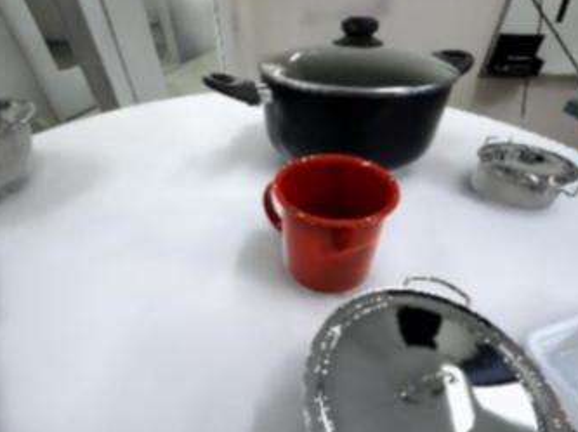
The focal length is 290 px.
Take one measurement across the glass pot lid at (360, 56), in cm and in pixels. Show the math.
True size ≈ 20.7 cm
Endpoints: (265, 56), (435, 56)
Size in pixels = 435 − 265 = 170 px
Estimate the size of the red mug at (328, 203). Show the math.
True size ≈ 11.2 cm
Endpoints: (297, 282), (347, 156)
Size in pixels = √((347 − 297)² + (282 − 156)²) = 136 px
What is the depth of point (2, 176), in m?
0.318
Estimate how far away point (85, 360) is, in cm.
19.2
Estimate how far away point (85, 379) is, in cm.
18.3
